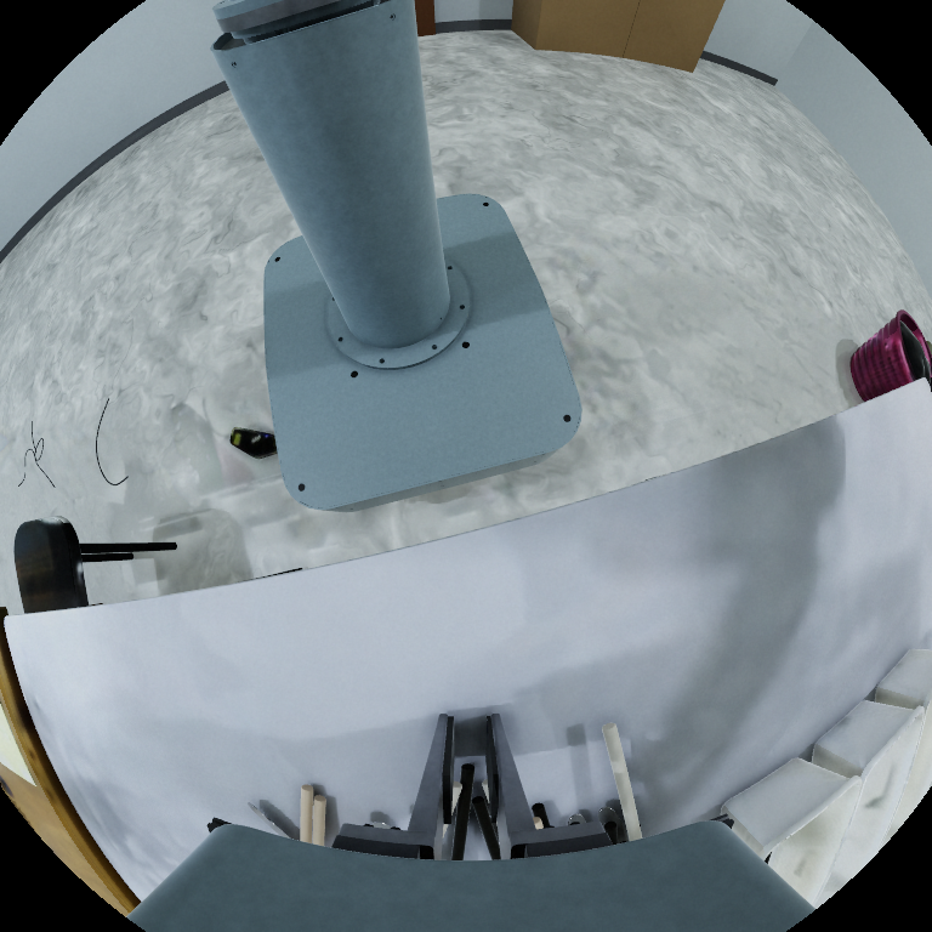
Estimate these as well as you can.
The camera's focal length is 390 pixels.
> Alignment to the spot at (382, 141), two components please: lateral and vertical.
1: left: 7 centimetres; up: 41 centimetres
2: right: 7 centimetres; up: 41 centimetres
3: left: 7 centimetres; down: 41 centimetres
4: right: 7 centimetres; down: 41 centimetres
1: left: 7 centimetres; up: 41 centimetres
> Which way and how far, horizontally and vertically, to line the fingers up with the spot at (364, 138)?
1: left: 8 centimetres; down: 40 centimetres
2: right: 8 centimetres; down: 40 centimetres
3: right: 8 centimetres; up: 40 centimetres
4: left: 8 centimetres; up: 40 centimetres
4: left: 8 centimetres; up: 40 centimetres
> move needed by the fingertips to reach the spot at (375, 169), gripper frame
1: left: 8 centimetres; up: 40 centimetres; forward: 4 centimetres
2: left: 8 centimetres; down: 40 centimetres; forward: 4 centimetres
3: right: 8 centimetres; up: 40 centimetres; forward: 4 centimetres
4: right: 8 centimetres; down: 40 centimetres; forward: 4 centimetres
1: left: 8 centimetres; up: 40 centimetres; forward: 4 centimetres
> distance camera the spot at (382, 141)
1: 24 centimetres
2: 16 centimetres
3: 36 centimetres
1: 24 centimetres
